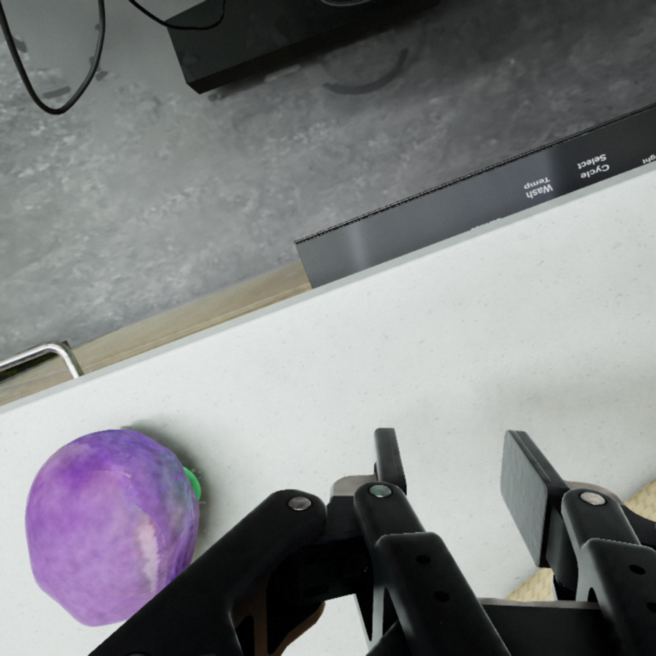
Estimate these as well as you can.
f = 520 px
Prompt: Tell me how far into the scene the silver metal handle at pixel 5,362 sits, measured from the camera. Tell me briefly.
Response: Somewhere near 362 millimetres.

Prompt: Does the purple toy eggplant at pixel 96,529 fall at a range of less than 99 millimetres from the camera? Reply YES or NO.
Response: NO

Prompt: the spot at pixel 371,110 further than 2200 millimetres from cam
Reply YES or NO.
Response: NO

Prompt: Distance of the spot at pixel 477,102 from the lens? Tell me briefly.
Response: Estimated at 1028 millimetres.

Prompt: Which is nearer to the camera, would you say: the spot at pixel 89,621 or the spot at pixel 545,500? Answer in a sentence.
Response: The closer one is the spot at pixel 545,500.

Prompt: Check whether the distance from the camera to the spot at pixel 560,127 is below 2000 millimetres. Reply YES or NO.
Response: YES

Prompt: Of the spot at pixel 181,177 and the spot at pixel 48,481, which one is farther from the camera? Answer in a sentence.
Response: That's the spot at pixel 181,177.

